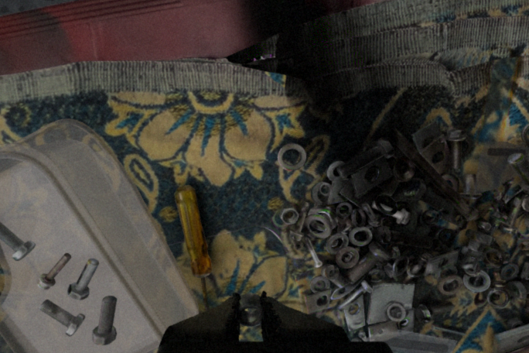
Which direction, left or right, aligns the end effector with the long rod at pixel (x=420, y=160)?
right
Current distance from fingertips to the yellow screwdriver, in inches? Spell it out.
four inches
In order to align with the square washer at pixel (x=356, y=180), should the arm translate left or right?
right
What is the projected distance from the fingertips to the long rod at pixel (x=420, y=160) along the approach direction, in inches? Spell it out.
four inches
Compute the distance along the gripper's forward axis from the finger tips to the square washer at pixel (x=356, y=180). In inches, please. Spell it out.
four inches
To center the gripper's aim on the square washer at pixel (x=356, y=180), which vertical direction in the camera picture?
up
